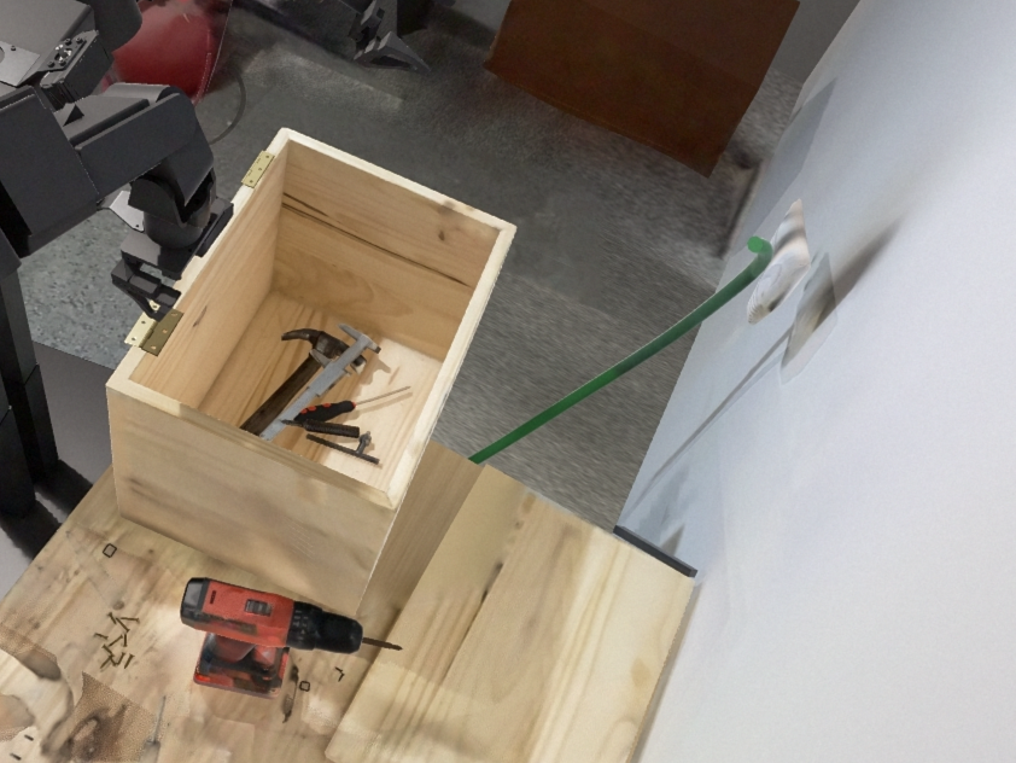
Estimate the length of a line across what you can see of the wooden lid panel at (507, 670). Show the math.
Actual span ≈ 34.2 cm
Edges: (401, 611), (633, 741)
Apparent span = sqrt((633 - 401)^2 + (741 - 611)^2) = 266 px
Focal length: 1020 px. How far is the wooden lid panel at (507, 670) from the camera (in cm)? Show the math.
Distance = focal length * actual span / apparent span = 1020 * 34.2 / 266 = 131.1 cm
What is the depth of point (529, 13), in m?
2.421
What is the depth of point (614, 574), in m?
1.434
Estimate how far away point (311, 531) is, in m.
1.187
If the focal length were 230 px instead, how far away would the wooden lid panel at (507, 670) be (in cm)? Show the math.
Distance = focal length * actual span / apparent span = 230 * 34.2 / 266 = 29.6 cm
